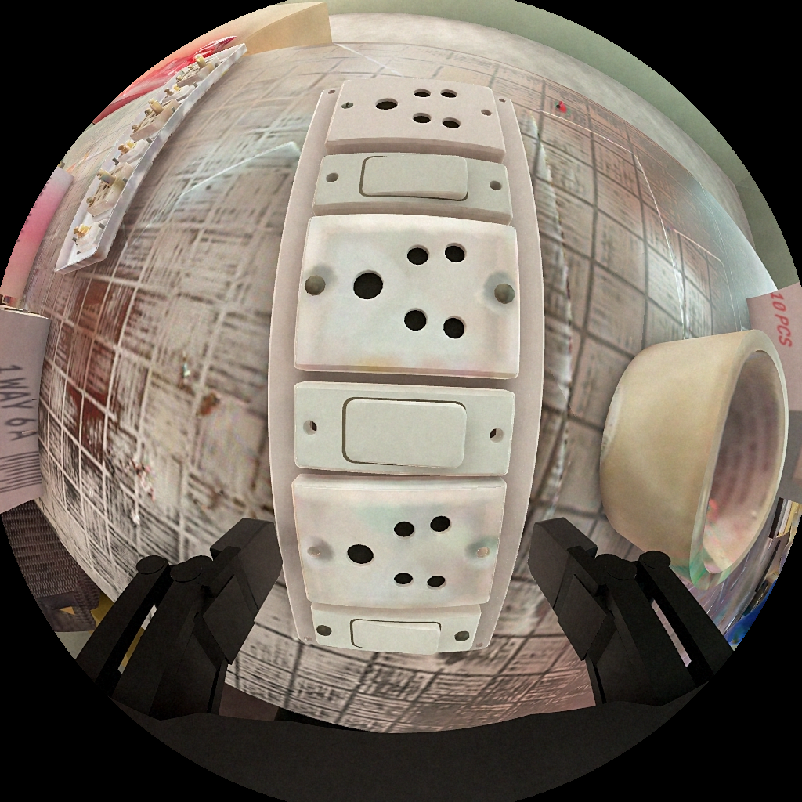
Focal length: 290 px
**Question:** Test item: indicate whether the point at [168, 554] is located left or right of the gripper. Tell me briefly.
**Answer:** Left for the point at [168, 554].

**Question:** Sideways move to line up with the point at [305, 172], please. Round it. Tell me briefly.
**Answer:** It's 3 cm to the left.

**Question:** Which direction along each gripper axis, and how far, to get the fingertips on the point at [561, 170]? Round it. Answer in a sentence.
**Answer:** The point at [561, 170] is 8 cm to the right, 15 cm up and 4 cm forward.

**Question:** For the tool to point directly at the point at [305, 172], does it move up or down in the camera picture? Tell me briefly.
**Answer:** Up, as the camera sees it.

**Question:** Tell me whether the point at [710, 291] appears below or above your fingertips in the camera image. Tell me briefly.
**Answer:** In the camera image, the point at [710, 291] is above the fingertips.

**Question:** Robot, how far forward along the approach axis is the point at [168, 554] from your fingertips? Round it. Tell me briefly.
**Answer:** That'd be 2 cm.

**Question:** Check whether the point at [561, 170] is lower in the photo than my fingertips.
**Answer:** No.

